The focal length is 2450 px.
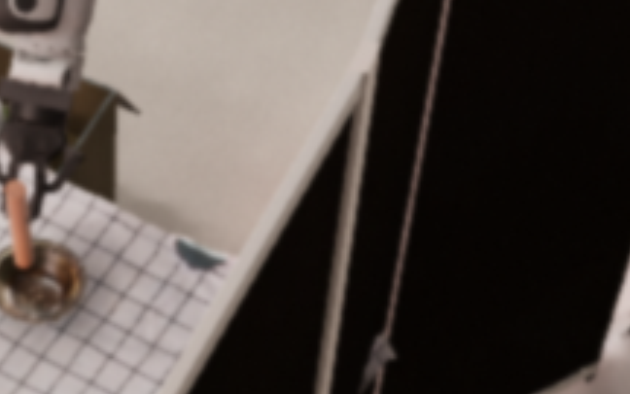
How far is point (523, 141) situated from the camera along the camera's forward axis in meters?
3.318

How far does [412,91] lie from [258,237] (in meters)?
0.738

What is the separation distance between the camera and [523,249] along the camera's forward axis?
3572 mm

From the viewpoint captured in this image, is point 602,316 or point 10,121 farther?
point 602,316

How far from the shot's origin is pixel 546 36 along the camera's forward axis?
3.139 meters

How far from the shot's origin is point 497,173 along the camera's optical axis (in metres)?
3.340

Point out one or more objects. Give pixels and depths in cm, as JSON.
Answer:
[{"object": "reddish-brown rod", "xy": [16, 197], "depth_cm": 297.7}, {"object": "metal bowl", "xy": [39, 281], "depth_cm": 325.7}, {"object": "folding screen", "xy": [570, 97], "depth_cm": 330.4}]

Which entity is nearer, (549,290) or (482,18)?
(482,18)

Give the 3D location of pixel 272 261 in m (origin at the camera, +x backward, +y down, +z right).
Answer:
(-2.117, 0.055, -0.037)

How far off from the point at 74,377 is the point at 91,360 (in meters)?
0.034

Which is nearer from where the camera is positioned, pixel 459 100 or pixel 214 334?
pixel 214 334

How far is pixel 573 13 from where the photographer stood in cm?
313.2

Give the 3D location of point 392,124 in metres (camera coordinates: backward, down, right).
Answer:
(-2.599, -0.077, 0.082)

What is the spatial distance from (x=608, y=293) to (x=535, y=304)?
0.598 ft

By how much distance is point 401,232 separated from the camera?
316.4 cm

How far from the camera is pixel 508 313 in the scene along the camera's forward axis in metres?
3.711

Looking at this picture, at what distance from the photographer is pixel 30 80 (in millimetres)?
2971

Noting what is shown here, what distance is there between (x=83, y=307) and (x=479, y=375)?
2.671ft
